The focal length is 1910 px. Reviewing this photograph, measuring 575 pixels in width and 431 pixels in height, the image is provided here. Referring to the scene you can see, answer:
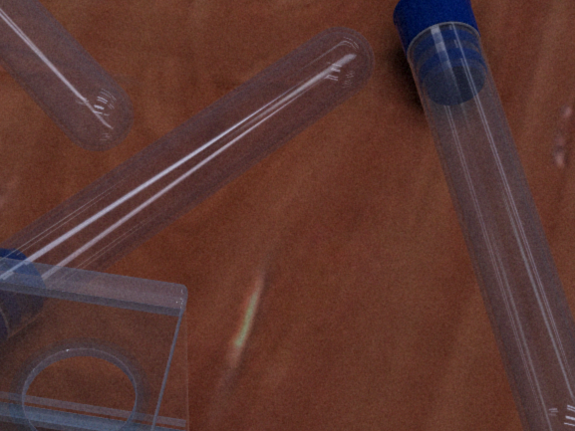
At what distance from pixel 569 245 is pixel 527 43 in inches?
1.66

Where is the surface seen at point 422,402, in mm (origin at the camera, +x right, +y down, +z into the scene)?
(19, 27, 271)

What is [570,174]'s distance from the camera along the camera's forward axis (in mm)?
298

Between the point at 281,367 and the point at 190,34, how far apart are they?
0.067 metres

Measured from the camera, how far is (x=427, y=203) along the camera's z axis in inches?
11.57

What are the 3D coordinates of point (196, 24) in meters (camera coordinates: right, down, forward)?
(-0.015, -0.032, 0.316)

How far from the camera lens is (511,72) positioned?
311 mm

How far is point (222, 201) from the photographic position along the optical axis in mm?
293

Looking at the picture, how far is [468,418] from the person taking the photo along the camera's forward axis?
0.270 metres

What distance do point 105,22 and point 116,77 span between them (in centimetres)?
1.2

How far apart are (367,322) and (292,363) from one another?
1.3 cm

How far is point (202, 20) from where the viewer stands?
317 millimetres

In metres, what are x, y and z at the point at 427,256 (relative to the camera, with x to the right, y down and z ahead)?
(0.021, 0.006, 0.287)

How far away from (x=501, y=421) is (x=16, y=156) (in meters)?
0.086

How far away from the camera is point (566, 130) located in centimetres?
30.4

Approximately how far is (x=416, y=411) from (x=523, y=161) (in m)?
0.050

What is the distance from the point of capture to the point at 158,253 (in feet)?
0.940

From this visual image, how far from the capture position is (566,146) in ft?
0.990
